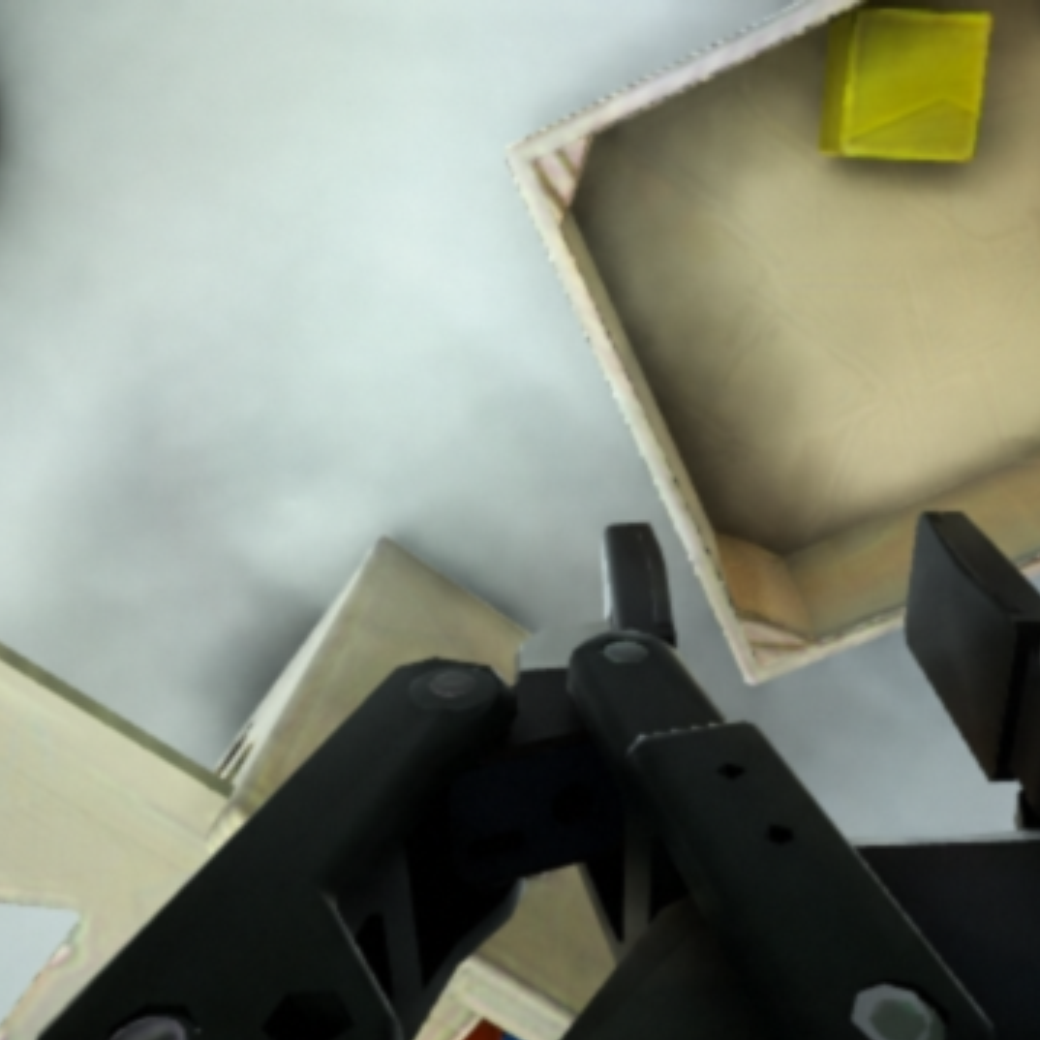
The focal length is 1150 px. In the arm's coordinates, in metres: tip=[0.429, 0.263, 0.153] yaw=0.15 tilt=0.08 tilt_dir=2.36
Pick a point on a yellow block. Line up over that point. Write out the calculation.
Yellow block: at (872, 76)
Where the gripper would land: (702, 381)
Error right in the picture ≈ 0.034 m
Error up in the picture ≈ 0.072 m
Picture right, in the arm's axes = (cos(yaw), sin(yaw)) = (cos(0.15), sin(0.15)) = (0.989, 0.149)
Picture up, in the arm's axes = (-sin(yaw), cos(yaw)) = (-0.149, 0.989)
Move = error right * picture right + error up * picture up = 0.034 * (0.989, 0.149) + 0.072 * (-0.149, 0.989) = (0.023, 0.076) m
Target = tip + move = (0.429, 0.263) + (0.023, 0.076) = (0.452, 0.339) m
Distance to move = sqrt(0.023^2 + 0.076^2) = 0.079 m
Lined up before the move (within 0.02 m)? 0.079 >= 0.02, so no
